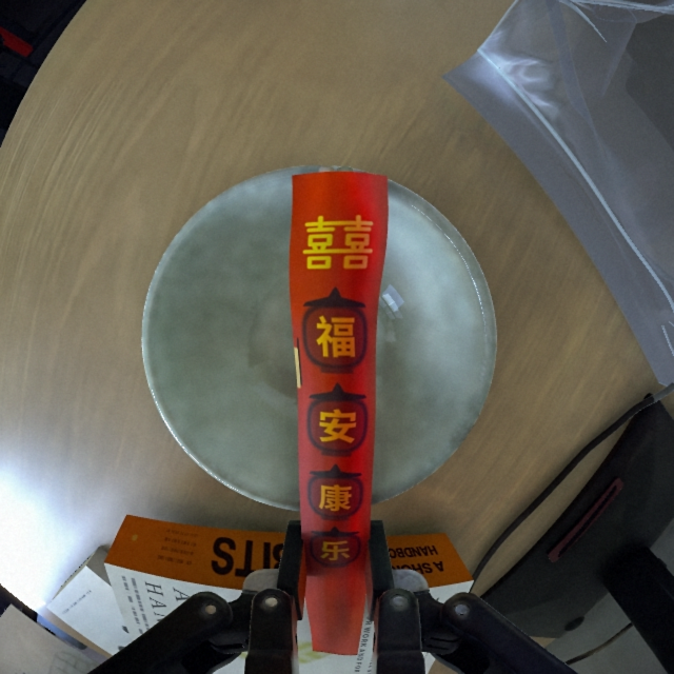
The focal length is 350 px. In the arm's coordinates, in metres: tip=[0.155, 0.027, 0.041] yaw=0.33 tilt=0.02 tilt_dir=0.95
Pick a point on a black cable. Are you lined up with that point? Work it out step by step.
Black cable: at (499, 539)
Where the gripper would land: (334, 458)
Gap right in the picture ≈ 0.119 m
Gap up in the picture ≈ -0.078 m
Picture right, in the arm's axes = (cos(yaw), sin(yaw)) = (cos(0.33), sin(0.33)) = (0.946, 0.324)
Picture up, in the arm's axes = (-sin(yaw), cos(yaw)) = (-0.324, 0.946)
Move = gap right × picture right + gap up × picture up = 0.119 × (0.946, 0.324) + (-0.078) × (-0.324, 0.946) = (0.138, -0.035) m
Target = tip + move = (0.155, 0.027) + (0.138, -0.035) = (0.293, -0.008) m
Length of the move = √(0.138² + (-0.035)²) = 0.142 m
Lined up (within 0.02 m)? 0.142 ≥ 0.02, so no
